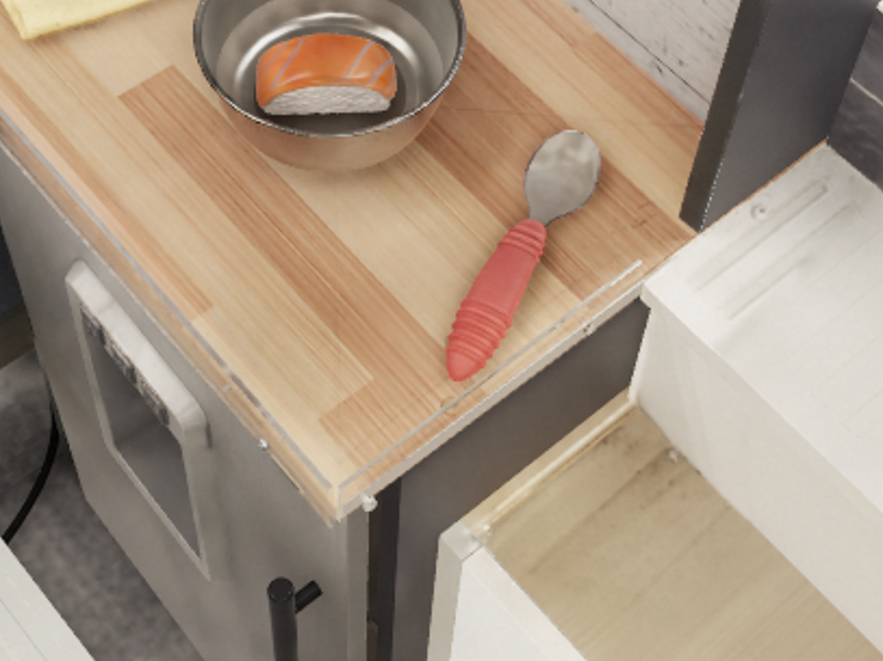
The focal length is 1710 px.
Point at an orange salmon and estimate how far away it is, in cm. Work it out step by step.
Position in the image: (298, 79)
Edge pixels: (256, 74), (394, 74)
Size in pixels = 394 − 256 = 138 px
Physical size ≈ 6.1 cm
Depth = focal length × physical size / size in pixels = 1710 × 6.1 / 138 = 75.6 cm
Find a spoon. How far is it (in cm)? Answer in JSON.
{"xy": [493, 310], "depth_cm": 69.4}
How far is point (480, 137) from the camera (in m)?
0.760
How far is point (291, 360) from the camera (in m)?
0.687
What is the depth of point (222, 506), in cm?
86.9
